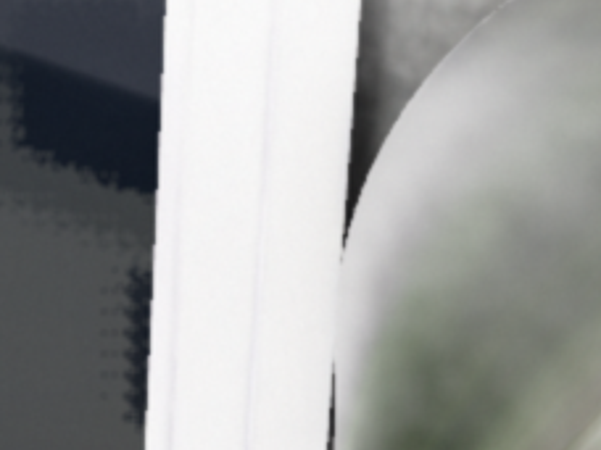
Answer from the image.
How far is the surface at column 122, row 403 from me, looking through this camera in mm?
159
In this picture, how far from the camera is the surface at column 409, row 177 in mm?
125
is the camera less than 100 mm away from the surface at column 199, row 190
No.
